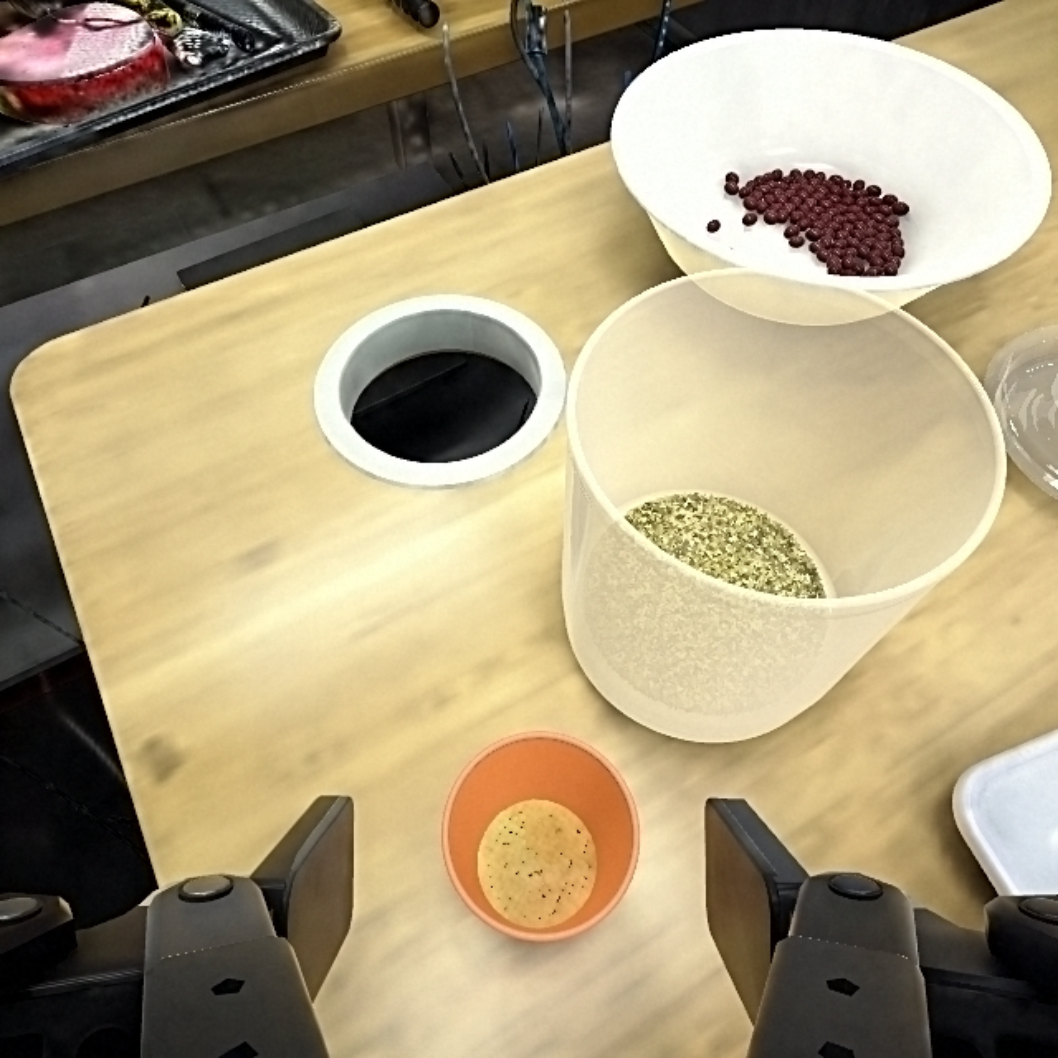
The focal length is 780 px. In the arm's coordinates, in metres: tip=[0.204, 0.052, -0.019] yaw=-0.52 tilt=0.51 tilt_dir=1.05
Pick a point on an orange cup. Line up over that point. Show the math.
Orange cup: pixel (524, 762)
Going straight down, the gripper lands at: (531, 896)
Error right in the picture ≈ -0.002 m
Error up in the picture ≈ 0.025 m
Picture right, in the arm's axes = (cos(yaw), sin(yaw)) = (cos(-0.52), sin(-0.52)) = (0.868, -0.497)
Picture up, in the arm's axes = (-sin(yaw), cos(yaw)) = (0.497, 0.868)
Move = error right × picture right + error up × picture up = -0.002 × (0.868, -0.497) + 0.025 × (0.497, 0.868) = (0.011, 0.023) m
Target = tip + move = (0.204, 0.052) + (0.011, 0.023) = (0.215, 0.075) m
Length of the move = √(0.011² + 0.023²) = 0.025 m
Lined up before the move (within 0.02 m)? 0.025 ≥ 0.02, so no
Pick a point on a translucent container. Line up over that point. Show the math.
Translucent container: pixel (901, 508)
Going straight down, the gripper lands at: (531, 896)
Error right in the picture ≈ 0.093 m
Error up in the picture ≈ 0.083 m
Picture right, in the arm's axes = (cos(yaw), sin(yaw)) = (cos(-0.52), sin(-0.52)) = (0.868, -0.497)
Picture up, in the arm's axes = (-sin(yaw), cos(yaw)) = (0.497, 0.868)
Move = error right × picture right + error up × picture up = 0.093 × (0.868, -0.497) + 0.083 × (0.497, 0.868) = (0.122, 0.026) m
Target = tip + move = (0.204, 0.052) + (0.122, 0.026) = (0.326, 0.078) m
Length of the move = √(0.122² + 0.026²) = 0.125 m
Lined up before the move (within 0.02 m)? 0.125 ≥ 0.02, so no
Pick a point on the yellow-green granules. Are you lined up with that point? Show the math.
Yellow-green granules: pixel (738, 561)
Going straight down, the gripper lands at: (531, 896)
Error right in the picture ≈ 0.062 m
Error up in the picture ≈ 0.092 m
Picture right, in the arm's axes = (cos(yaw), sin(yaw)) = (cos(-0.52), sin(-0.52)) = (0.868, -0.497)
Picture up, in the arm's axes = (-sin(yaw), cos(yaw)) = (0.497, 0.868)
Move = error right × picture right + error up × picture up = 0.062 × (0.868, -0.497) + 0.092 × (0.497, 0.868) = (0.100, 0.049) m
Target = tip + move = (0.204, 0.052) + (0.100, 0.049) = (0.304, 0.101) m
Length of the move = √(0.100² + 0.049²) = 0.111 m
Lined up (within 0.02 m)? 0.111 ≥ 0.02, so no
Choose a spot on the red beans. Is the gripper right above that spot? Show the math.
Red beans: pixel (759, 197)
Going straight down, the gripper lands at: (531, 896)
Error right in the picture ≈ 0.098 m
Error up in the picture ≈ 0.273 m
Picture right, in the arm's axes = (cos(yaw), sin(yaw)) = (cos(-0.52), sin(-0.52)) = (0.868, -0.497)
Picture up, in the arm's axes = (-sin(yaw), cos(yaw)) = (0.497, 0.868)
Move = error right × picture right + error up × picture up = 0.098 × (0.868, -0.497) + 0.273 × (0.497, 0.868) = (0.221, 0.188) m
Target = tip + move = (0.204, 0.052) + (0.221, 0.188) = (0.425, 0.240) m
Length of the move = √(0.221² + 0.188²) = 0.290 m
Lined up (within 0.02 m)? 0.290 ≥ 0.02, so no
